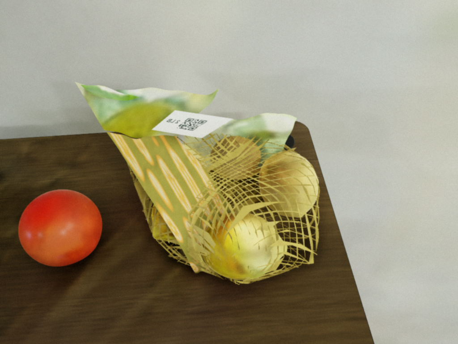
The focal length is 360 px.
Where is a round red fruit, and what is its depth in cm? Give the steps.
Pixel: (53, 218)
Edge pixels: (43, 193), (77, 261)
Span in the image = sqrt((77 - 43)^2 + (261 - 193)^2) = 76 px
Actual span ≈ 5.9 cm
Depth = focal length * actual span / span in the image = 360 * 5.9 / 76 = 27.9 cm
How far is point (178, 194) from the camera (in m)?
0.275
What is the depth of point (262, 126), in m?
0.318
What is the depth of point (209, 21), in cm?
43.6
